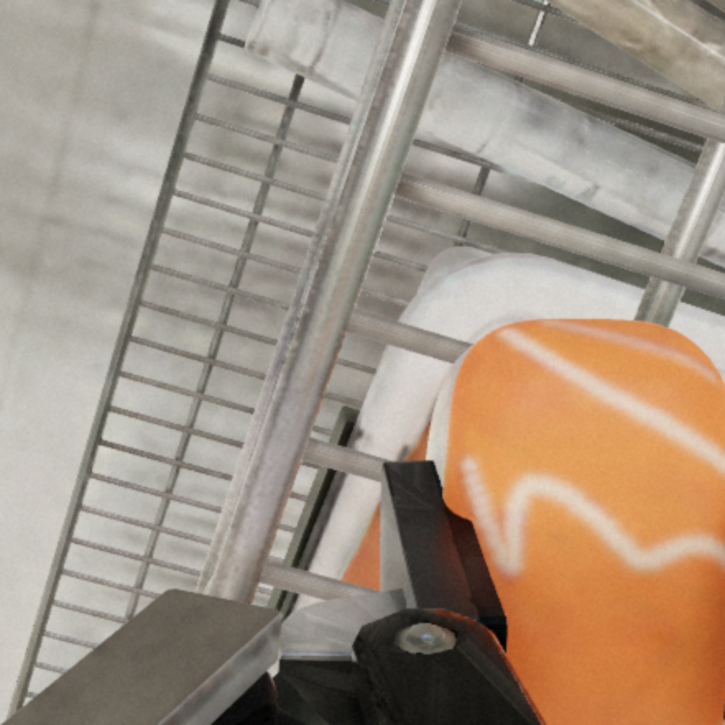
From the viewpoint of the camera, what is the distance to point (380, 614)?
142 millimetres

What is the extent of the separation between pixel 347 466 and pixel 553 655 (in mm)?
82

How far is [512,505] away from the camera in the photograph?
0.153 meters

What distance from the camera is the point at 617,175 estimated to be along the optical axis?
0.772 m

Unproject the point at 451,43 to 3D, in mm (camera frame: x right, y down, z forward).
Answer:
(11, -41, 212)

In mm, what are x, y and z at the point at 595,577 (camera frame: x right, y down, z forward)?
(22, 20, 151)

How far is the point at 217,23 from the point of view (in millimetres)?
786

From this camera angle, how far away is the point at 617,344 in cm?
16.0

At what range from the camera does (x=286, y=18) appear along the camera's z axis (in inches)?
29.13

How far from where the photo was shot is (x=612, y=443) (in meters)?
0.154

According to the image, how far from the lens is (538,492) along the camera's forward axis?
15.3 cm

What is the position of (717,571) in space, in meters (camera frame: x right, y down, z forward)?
(0.034, 0.020, 0.153)

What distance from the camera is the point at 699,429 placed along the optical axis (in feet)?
0.511
